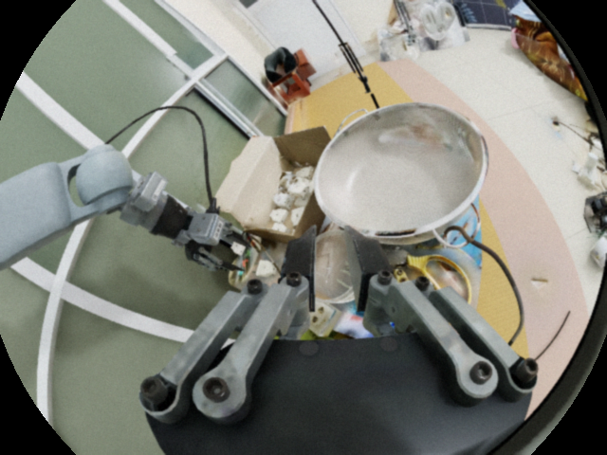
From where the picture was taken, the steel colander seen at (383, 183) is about 39 centimetres away.
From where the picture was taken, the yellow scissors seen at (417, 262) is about 29 centimetres away.
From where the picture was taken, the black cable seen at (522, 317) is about 14 centimetres away.
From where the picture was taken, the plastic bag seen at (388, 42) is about 123 centimetres away.
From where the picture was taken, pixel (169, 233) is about 30 centimetres away.
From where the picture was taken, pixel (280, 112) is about 158 centimetres away.
